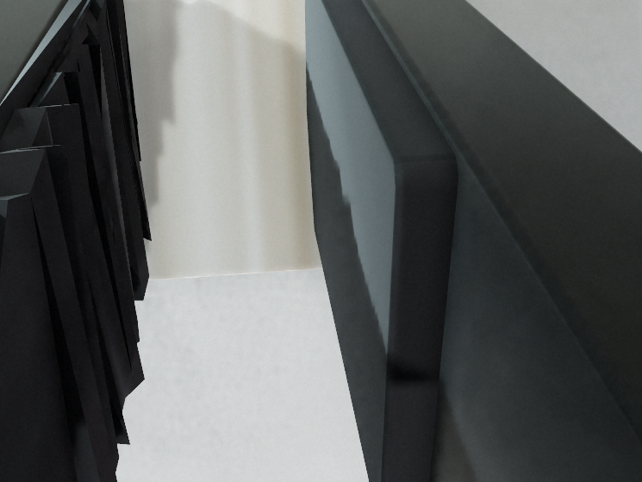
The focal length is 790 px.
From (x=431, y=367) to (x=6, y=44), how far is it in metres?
0.036

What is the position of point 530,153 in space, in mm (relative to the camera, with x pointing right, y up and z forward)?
(10, 4, 38)

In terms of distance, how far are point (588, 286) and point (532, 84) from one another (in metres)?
0.019

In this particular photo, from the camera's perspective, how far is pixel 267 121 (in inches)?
3.32

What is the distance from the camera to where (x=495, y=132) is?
40 millimetres

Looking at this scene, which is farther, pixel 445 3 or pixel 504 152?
pixel 445 3

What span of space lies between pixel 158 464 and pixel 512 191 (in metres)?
0.122

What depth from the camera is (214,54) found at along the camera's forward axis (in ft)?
0.274

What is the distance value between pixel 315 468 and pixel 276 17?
89 millimetres

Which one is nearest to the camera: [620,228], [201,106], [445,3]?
[620,228]

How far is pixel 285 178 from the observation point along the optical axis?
0.278 ft

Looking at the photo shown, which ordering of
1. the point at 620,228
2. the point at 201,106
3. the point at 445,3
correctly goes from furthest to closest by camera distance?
the point at 201,106
the point at 445,3
the point at 620,228

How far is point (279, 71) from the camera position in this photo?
0.084 metres

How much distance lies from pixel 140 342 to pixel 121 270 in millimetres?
78

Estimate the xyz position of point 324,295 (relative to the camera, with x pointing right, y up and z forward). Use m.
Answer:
(0.000, -0.010, 0.143)

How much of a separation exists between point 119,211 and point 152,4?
0.027 meters

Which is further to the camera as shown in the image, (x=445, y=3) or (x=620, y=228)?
(x=445, y=3)

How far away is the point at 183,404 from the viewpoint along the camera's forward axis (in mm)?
142

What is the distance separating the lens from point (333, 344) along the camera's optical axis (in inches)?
5.65

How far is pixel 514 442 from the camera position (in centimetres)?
3.4

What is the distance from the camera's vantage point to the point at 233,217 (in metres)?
0.084

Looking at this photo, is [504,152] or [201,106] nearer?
[504,152]

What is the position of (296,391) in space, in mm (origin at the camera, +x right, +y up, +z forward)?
(-5, -27, 143)
